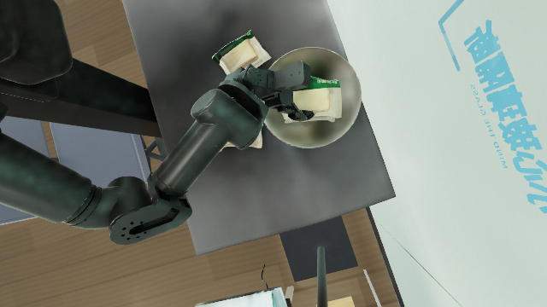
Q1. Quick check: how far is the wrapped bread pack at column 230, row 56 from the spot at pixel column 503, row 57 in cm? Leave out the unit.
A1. 71.5

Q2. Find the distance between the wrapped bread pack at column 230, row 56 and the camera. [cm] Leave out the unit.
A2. 81.5

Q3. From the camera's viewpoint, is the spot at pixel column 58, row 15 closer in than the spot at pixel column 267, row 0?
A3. Yes

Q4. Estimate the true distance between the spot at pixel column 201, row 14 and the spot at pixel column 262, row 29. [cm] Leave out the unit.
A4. 24.1

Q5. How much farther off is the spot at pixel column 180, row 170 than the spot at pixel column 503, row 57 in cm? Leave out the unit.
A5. 23.9

